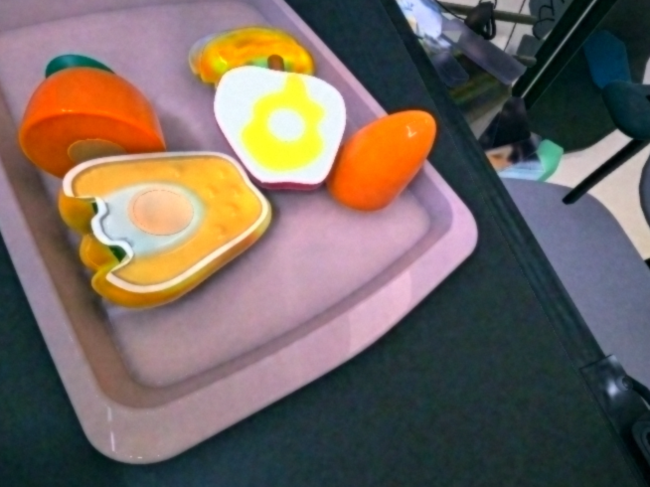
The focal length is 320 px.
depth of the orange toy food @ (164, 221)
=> About 104 millimeters.
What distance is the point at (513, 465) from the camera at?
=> About 103 millimeters.
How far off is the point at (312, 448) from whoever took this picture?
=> About 99 millimeters.
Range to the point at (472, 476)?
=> About 100 millimeters.
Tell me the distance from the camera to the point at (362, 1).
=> About 229 millimeters.
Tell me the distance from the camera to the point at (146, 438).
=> About 83 millimeters.
